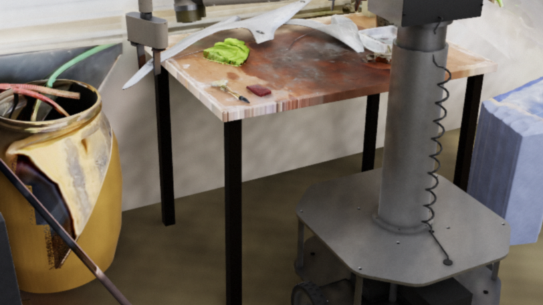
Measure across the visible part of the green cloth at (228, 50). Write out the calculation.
Physical size ≈ 13.9 cm
Edges: (210, 47), (249, 55)
Apparent size = √((249 - 210)² + (55 - 47)²) = 40 px
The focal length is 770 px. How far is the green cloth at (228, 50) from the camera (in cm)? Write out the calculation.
Depth = focal length × physical size / apparent size = 770 × 13.9 / 40 = 267.6 cm
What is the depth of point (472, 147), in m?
2.80
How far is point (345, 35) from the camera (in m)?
2.71
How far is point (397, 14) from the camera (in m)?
2.00
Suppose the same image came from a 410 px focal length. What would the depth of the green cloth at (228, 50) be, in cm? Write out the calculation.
Depth = focal length × physical size / apparent size = 410 × 13.9 / 40 = 142.5 cm
